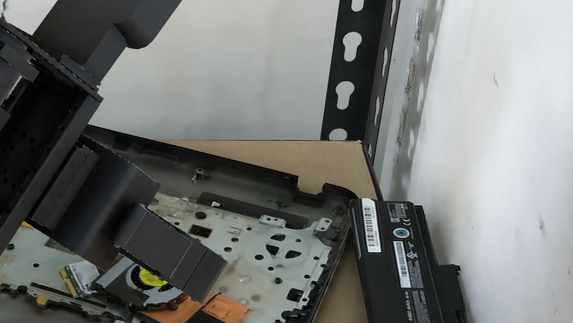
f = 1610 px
Q1. checking depth order, the black laptop battery near (392, 246) or the surface at (569, 52) nearer the camera?
A1. The surface at (569, 52).

Q2. Give the depth of the surface at (309, 16) relative to the camera.
A2. Approximately 111.8 cm.

Q3. For the surface at (179, 196) and the surface at (128, 21), whose distance to the camera is larger?
A3. The surface at (179, 196).

Q4. what is distance of the surface at (84, 59) to the camera
A4. Approximately 77.5 cm.

Q5. How far apart are the surface at (257, 92) and the black laptop battery near (392, 246) in real space, point to point?
A5. Approximately 21.5 cm.

Q6. Which is more close to camera, the surface at (257, 92) or the surface at (196, 277)?
A6. The surface at (196, 277).

Q7. Q: distance between the surface at (309, 16) and the surface at (179, 196)?
A7. Approximately 17.4 cm.

Q8. Please compute the straight-line distance between the surface at (84, 59) and the surface at (128, 21).
A8. Approximately 2.8 cm.

